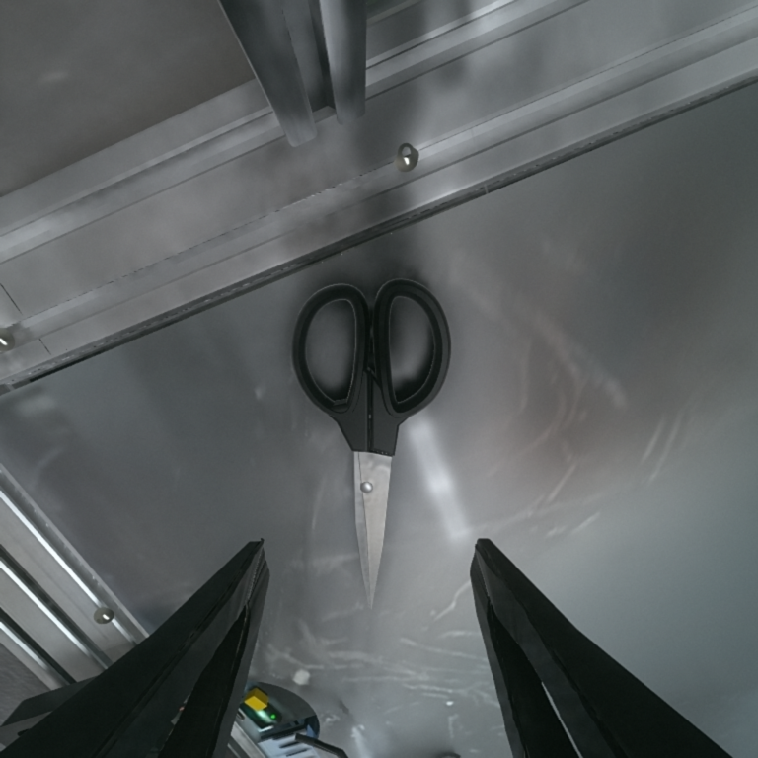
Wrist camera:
Input: Relative to the claw's center line in the wrist camera, how far up or down is the spot at (137, 614) in cm? No need to be exact.
Output: down by 11
Input: In the left-right direction, how far is the spot at (131, 263) from the fingers in cm? No need to be exact.
Output: left by 10
Input: What left-right shift would put the TCP in line with the spot at (137, 614) in cm? No need to be exact.
Output: left by 14
Input: Relative to the TCP, is the spot at (409, 227) off to the right? Return a boolean.
Output: true
Input: How far does the black scissors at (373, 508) sit from the gripper fingertips in cm? No need to be exact.
Output: 6
Input: Compute the distance along the gripper's forward axis from the finger tips to the spot at (137, 614). Report lengths in cm. No need to be exact.
Output: 5
Input: How far forward, along the gripper's axis, is the spot at (409, 227) from the tips of the jaws in cm? No need to be exact.
Output: 7
